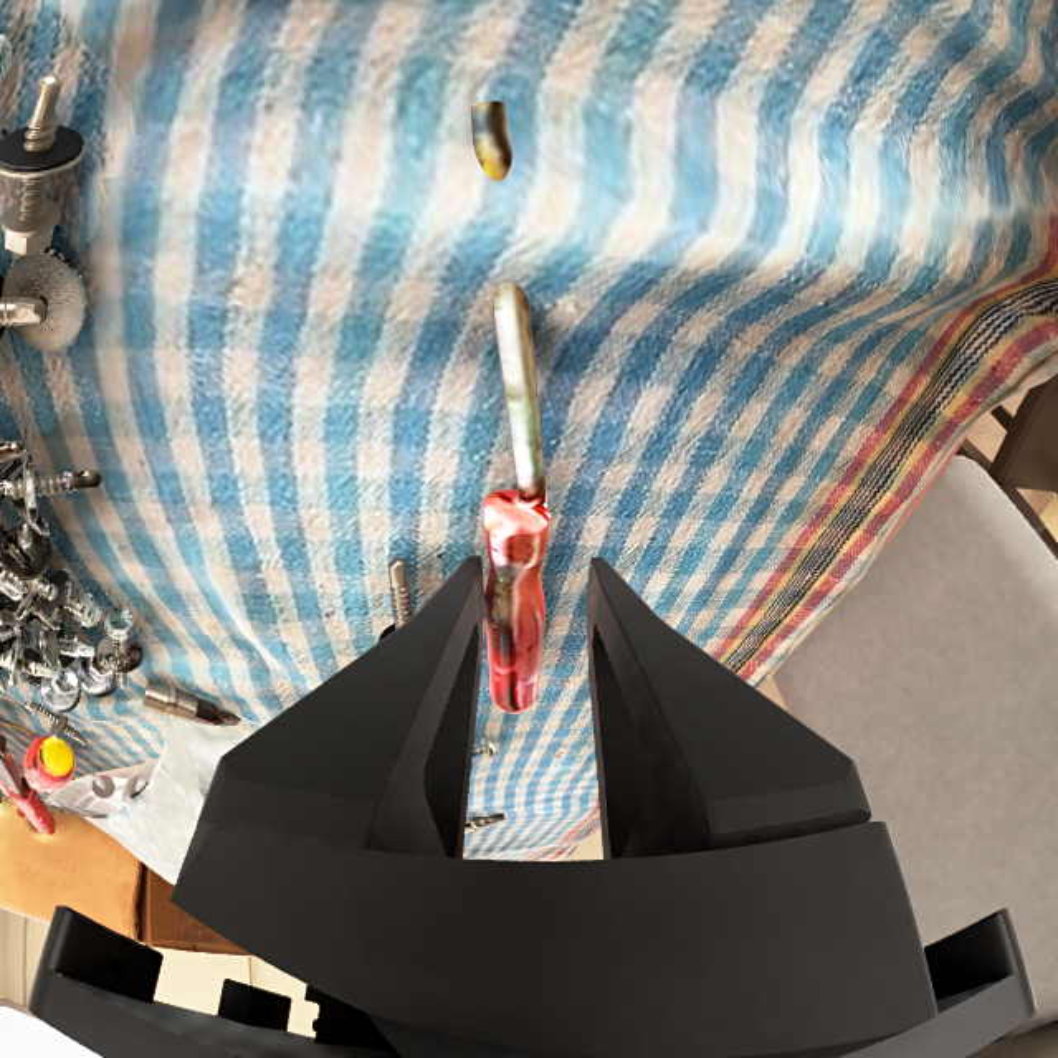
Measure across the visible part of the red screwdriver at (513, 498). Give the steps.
Real span ≈ 1.2 cm
Endpoints: (486, 498), (547, 498)
Span in pixels = 547 − 486 = 61 px
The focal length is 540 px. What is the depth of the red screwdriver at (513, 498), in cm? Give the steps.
Distance from the camera = focal length × real span ÷ span in pixels = 540 × 1.2 ÷ 61 = 10.6 cm
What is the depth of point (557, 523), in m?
0.120
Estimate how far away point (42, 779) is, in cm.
14.5
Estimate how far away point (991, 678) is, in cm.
16.8
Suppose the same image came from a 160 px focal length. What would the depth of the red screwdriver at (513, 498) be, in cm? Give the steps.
Distance from the camera = focal length × real span ÷ span in pixels = 160 × 1.2 ÷ 61 = 3.1 cm
